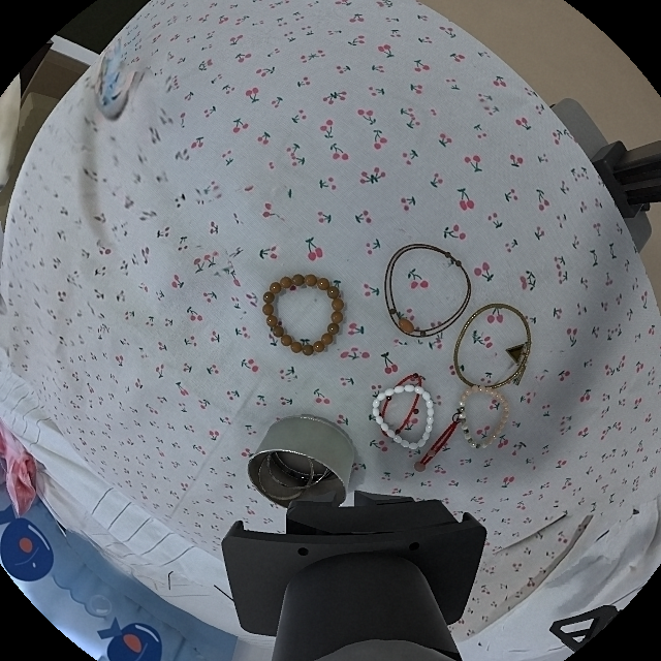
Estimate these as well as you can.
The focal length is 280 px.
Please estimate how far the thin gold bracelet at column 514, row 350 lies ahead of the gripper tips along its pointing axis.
1.4 cm.
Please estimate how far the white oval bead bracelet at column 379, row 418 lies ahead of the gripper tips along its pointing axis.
7.3 cm.
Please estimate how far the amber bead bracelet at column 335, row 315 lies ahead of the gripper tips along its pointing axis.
3.5 cm.
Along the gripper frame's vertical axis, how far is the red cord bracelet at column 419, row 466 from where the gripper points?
Down 1.0 cm.
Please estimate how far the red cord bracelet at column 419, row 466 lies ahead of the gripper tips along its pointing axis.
8.3 cm.
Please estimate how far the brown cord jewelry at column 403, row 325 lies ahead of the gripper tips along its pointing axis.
3.1 cm.
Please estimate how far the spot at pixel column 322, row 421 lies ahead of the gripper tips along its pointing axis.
8.4 cm.
